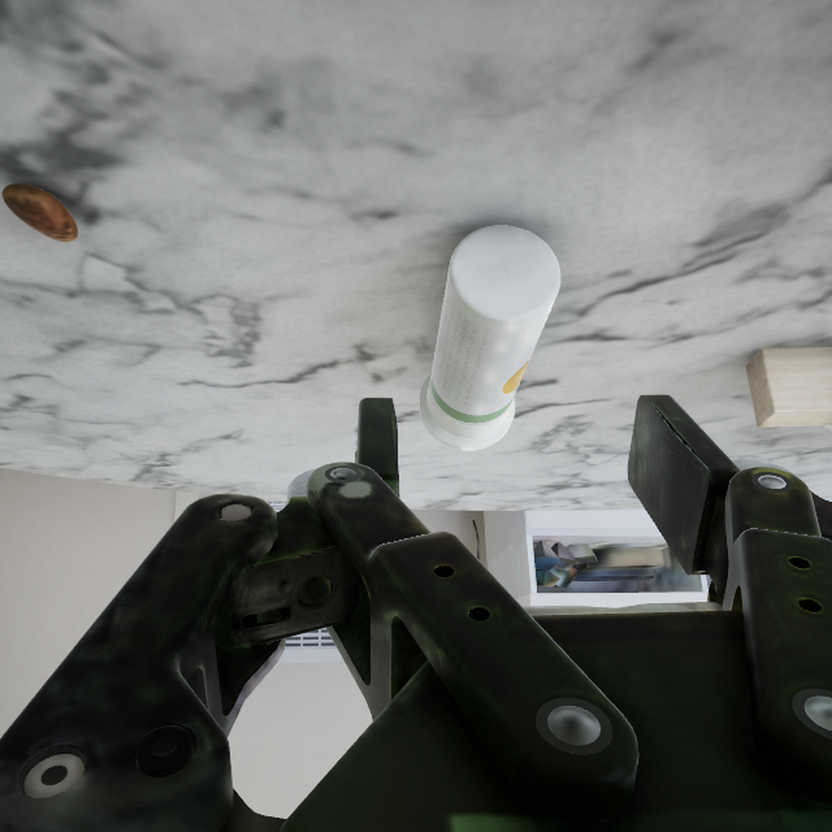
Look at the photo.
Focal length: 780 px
Would a 2 cm advance of the TCP along its approach vector fall short of the white tube near <506, 295>? Yes.
Self-check: in my camera frame, up or down to aim at the point at <203, 215>? Up.
From the camera's perspective on the wrist, up or down to point at the white tube near <506, 295>? Up.
Give the straight-line distance between the point at <35, 286> and the tool tip. ~14.7 cm.
how far ahead along the gripper direction is the point at <203, 215> ~4.8 cm.
Right or left: which way to slide the gripper toward the point at <203, 215>? Left.
